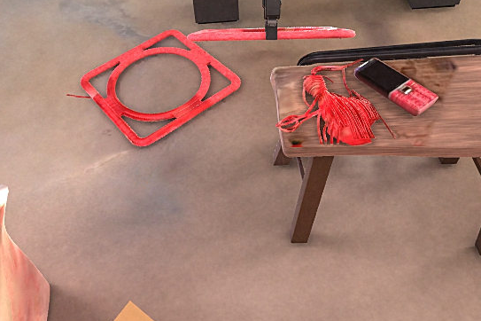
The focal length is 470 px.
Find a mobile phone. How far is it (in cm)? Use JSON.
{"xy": [381, 72], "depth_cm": 75.3}
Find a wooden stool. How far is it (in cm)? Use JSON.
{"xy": [479, 82], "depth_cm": 74.3}
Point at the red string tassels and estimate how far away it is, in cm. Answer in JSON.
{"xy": [359, 120], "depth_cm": 70.4}
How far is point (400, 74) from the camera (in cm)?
74.6
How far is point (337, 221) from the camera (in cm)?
94.3
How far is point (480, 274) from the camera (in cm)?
84.3
